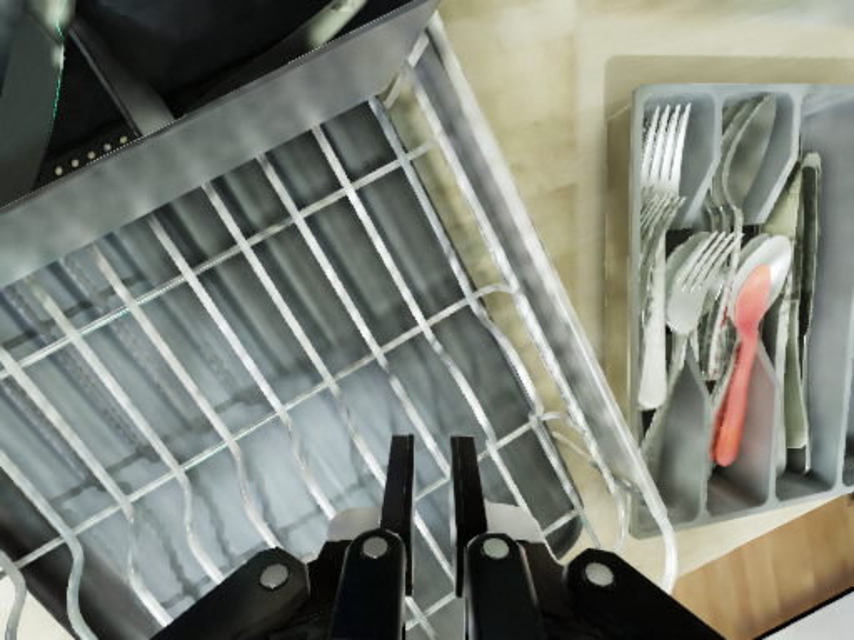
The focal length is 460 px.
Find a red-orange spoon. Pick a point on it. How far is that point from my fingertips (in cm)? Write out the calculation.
Where the fingertips would meet: at (431, 464), depth ≈ 13.8 cm
Red-orange spoon: at (758, 297), depth ≈ 34.7 cm
Ahead = object depth - fingertip depth = 34.7 - 13.8 = 20.9 cm
Right of the fingertips ≈ 24.7 cm
Down from the fingertips ≈ -6.0 cm
Straight-line distance = √(ahead² + right² + down²) = √(20.9² + 24.7² + (-6.0)²) = 32.9 cm
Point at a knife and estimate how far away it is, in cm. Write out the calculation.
Pixel: (811, 207)
Edges: (803, 394), (811, 165)
Apparent size = √((811 - 803)² + (394 - 165)²) = 229 px
Real size ≈ 17.8 cm
Distance = focal length · real size / apparent size = 460 · 17.8 / 229 = 35.8 cm
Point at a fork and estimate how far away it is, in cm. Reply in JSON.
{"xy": [683, 300], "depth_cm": 32.9}
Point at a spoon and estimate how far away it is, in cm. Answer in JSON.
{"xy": [736, 185], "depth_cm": 33.0}
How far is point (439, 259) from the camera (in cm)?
29.0
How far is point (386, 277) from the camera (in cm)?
28.3
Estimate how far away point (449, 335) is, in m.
0.299
